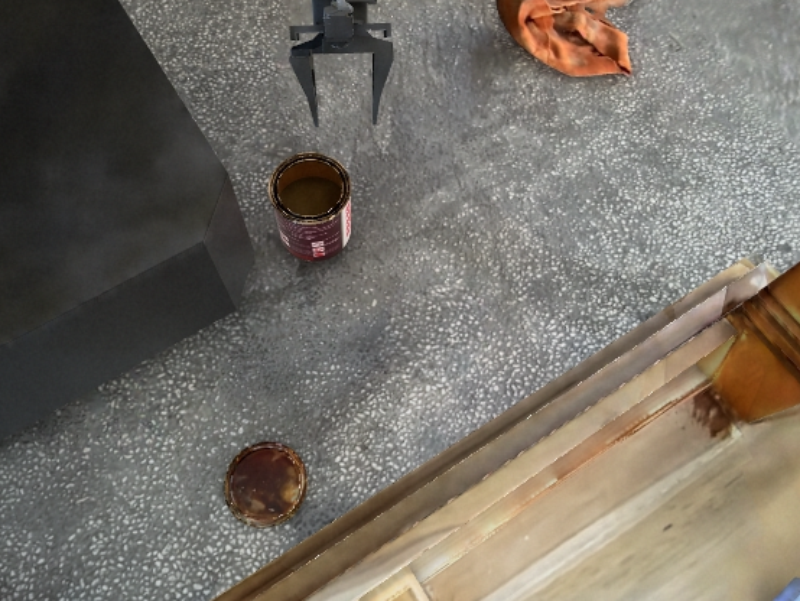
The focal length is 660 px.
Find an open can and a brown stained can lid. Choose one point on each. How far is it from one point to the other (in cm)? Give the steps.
Open can: at (301, 188), depth ~ 94.0 cm
Brown stained can lid: at (269, 497), depth ~ 83.8 cm
Offset across the image ~ 41.0 cm
Depth offset = 94.0 - 83.8 = 10.2 cm
Total distance = sqrt(offset across the image**2 + depth offset**2) = sqrt(41.0**2 + 10.2**2) = 42.2 cm
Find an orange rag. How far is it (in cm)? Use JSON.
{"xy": [550, 28], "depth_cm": 112.2}
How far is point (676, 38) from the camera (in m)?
1.14
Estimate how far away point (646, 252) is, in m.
0.99
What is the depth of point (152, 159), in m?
0.72
